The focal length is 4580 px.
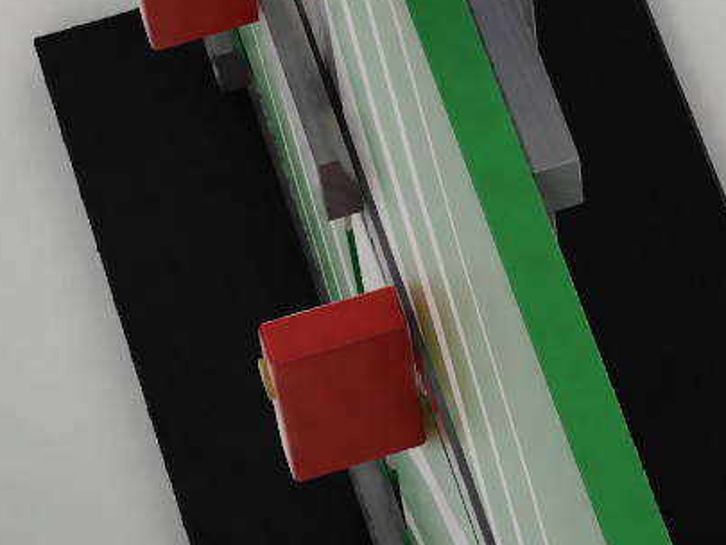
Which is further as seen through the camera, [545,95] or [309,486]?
[309,486]

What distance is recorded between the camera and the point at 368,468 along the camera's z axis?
2.631 ft

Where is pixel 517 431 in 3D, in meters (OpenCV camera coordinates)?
(0.019, 0.020, 0.574)

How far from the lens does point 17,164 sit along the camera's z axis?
888 mm

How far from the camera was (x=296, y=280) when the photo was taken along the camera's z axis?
855 mm

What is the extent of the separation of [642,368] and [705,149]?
4.9 centimetres

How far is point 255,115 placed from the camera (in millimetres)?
875

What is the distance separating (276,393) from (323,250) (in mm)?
136

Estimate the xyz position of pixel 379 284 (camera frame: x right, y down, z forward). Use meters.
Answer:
(0.002, 0.002, 0.699)

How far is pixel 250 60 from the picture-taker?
0.855 meters

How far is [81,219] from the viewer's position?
88.0 centimetres

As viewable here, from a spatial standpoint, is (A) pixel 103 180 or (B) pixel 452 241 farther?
(A) pixel 103 180

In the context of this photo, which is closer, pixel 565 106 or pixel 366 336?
pixel 366 336

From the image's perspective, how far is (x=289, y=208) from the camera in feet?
2.825

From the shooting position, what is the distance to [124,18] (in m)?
0.890

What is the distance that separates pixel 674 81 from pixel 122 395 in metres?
0.121

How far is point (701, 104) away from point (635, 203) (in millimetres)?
34
